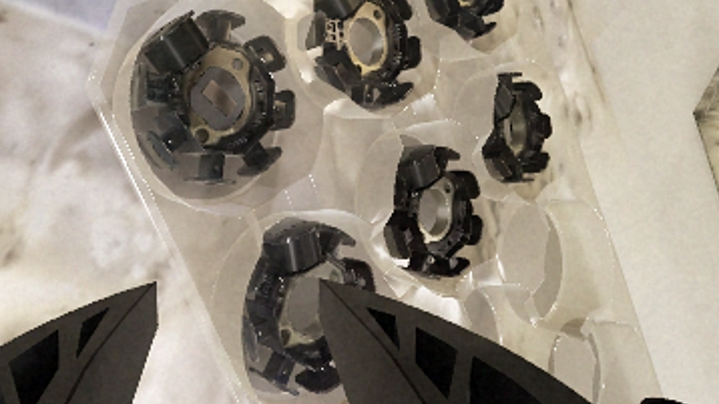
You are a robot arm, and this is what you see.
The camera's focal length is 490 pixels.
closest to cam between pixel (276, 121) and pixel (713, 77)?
Pixel (276, 121)
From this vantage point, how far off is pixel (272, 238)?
9.6 inches
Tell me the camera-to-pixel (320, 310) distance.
4.8 inches
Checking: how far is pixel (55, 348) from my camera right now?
3.2 inches
